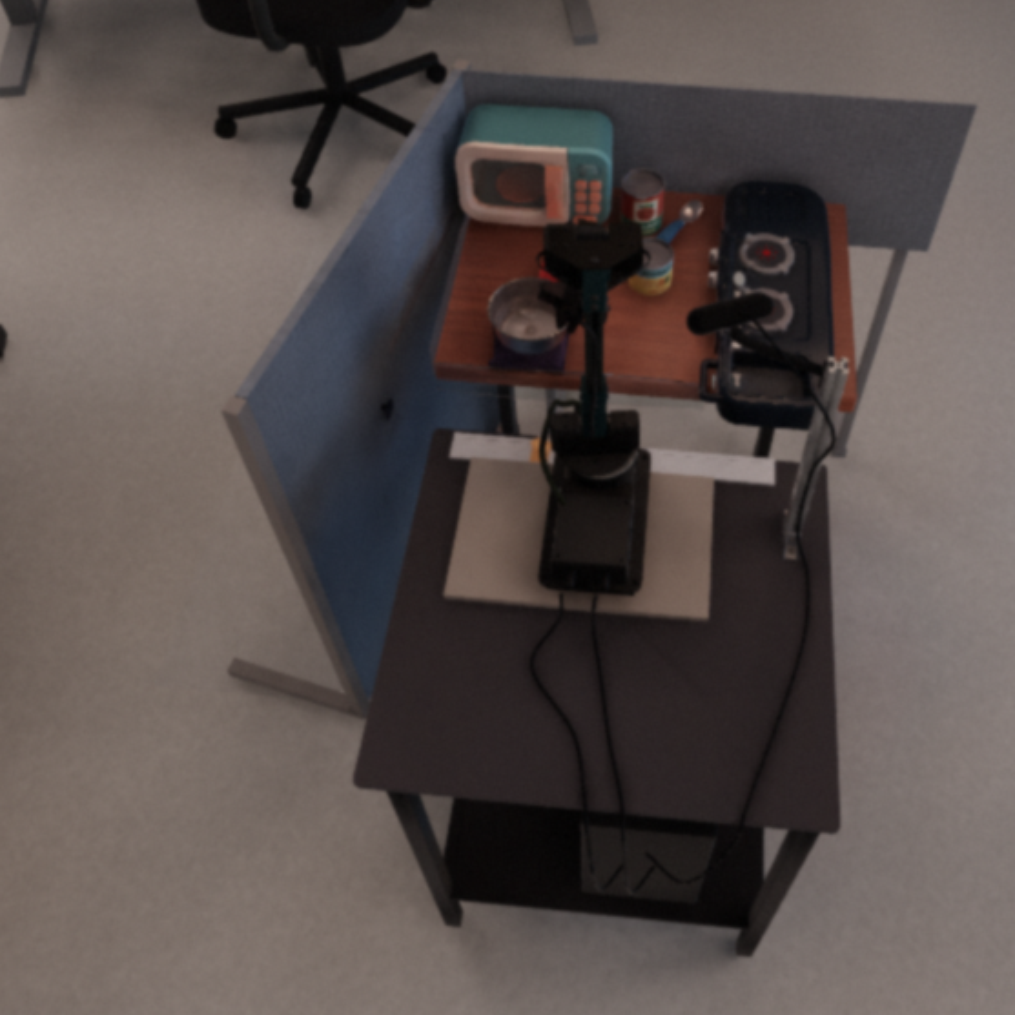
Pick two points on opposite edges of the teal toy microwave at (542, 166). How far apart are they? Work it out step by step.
True size ≈ 23.2 cm
Endpoints: (455, 161), (611, 170)
Size in the image = √((611 − 455)² + (170 − 161)²) = 156 px
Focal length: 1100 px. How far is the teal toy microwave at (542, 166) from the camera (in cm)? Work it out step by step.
Distance = focal length × true size ÷ size in the image = 1100 × 23.2 ÷ 156 = 163.6 cm
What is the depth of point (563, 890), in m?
1.637
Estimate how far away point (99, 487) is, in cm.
226.4
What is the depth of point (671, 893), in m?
1.591
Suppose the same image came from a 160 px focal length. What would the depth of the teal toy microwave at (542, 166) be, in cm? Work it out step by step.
Distance = focal length × true size ÷ size in the image = 160 × 23.2 ÷ 156 = 23.8 cm
